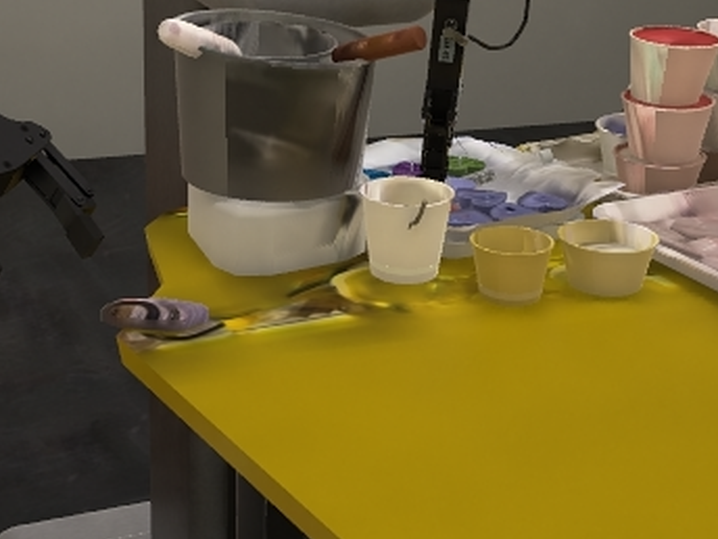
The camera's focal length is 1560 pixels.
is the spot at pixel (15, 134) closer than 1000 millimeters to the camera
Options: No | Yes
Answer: Yes
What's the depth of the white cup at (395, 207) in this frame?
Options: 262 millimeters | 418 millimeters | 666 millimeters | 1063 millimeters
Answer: 1063 millimeters
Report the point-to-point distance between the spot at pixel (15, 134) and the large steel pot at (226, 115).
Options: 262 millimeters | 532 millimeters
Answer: 262 millimeters
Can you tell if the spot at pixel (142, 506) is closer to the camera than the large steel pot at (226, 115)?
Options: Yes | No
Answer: No
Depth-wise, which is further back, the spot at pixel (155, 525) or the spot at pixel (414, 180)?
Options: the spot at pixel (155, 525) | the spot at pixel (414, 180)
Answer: the spot at pixel (155, 525)
